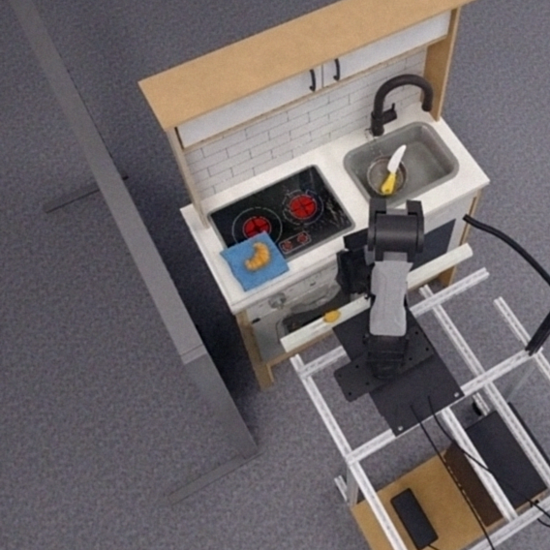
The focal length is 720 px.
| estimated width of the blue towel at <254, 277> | 0.11 metres |
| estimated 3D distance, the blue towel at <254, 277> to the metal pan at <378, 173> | 0.41 metres |
